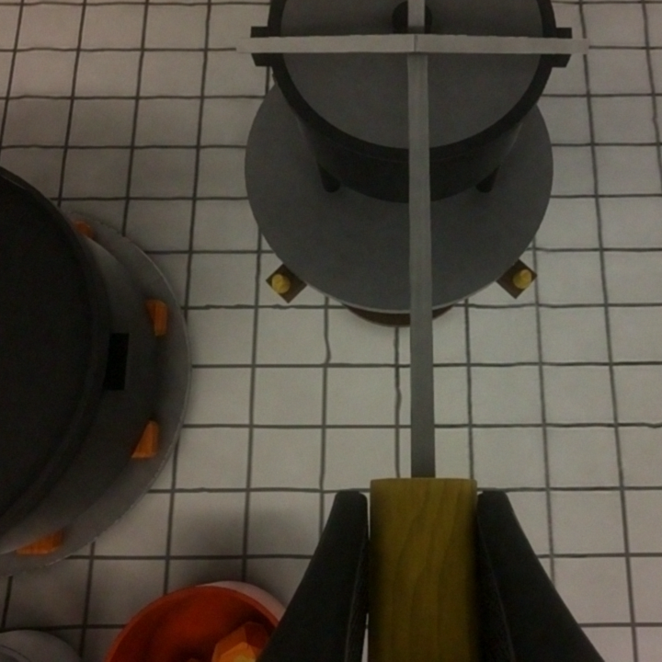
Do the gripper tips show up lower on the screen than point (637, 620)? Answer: No.
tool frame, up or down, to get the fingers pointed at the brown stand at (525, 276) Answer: In gripper coordinates, the vertical direction toward the brown stand at (525, 276) is down.
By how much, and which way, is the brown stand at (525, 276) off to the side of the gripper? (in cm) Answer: The off-center distance of the brown stand at (525, 276) from the gripper centerline is 5.3 cm to the right.
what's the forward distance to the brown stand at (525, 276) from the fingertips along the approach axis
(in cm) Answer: The brown stand at (525, 276) lies ahead of the gripper tips, along the gripper axis, by 15.9 cm.
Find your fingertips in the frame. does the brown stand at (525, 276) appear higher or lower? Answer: The brown stand at (525, 276) is higher in the frame.
